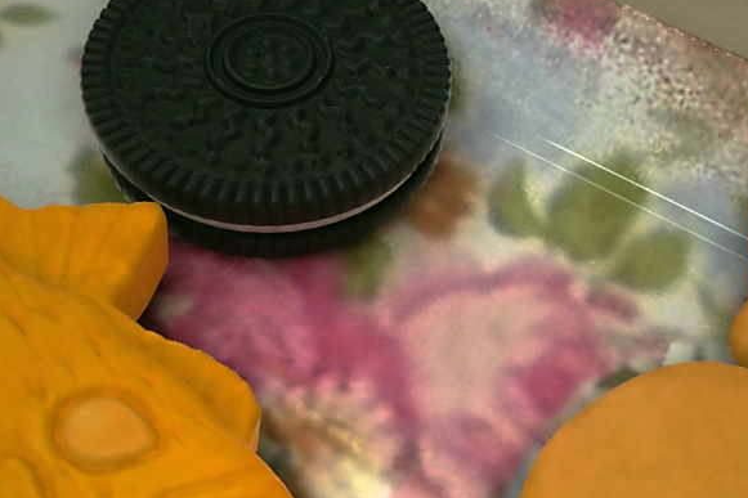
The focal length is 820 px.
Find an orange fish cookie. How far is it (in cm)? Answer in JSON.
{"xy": [12, 359], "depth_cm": 7.0}
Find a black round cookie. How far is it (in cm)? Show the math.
Location: (188, 97)
Edges: (82, 102), (449, 102)
Span in pixels = 449 − 82 = 367 px
True span ≈ 4.4 cm
Distance = focal length × true span ÷ span in pixels = 820 × 4.4 ÷ 367 = 9.8 cm
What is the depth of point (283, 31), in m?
0.104
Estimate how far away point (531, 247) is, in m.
0.108
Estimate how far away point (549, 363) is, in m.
0.099
